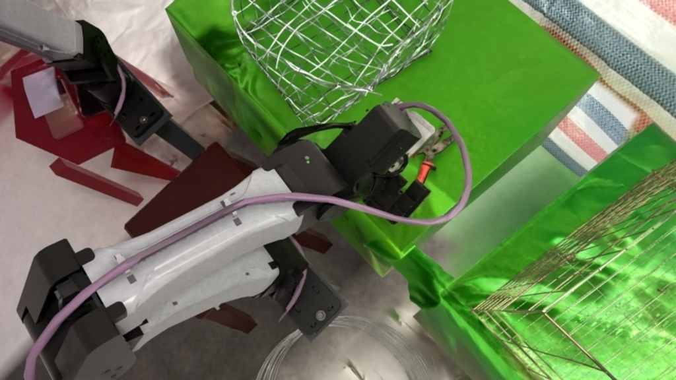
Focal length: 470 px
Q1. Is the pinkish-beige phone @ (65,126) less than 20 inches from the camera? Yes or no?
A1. No

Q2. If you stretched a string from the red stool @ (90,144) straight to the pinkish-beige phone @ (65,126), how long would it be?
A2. 2.8 inches

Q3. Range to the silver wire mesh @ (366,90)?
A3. 23.9 inches

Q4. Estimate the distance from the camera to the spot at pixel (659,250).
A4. 26.5 inches

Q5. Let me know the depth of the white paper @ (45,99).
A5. 41.1 inches

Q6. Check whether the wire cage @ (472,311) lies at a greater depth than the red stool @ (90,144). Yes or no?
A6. No

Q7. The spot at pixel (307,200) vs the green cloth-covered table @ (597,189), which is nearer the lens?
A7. The spot at pixel (307,200)

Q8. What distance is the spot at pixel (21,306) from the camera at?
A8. 15.8 inches

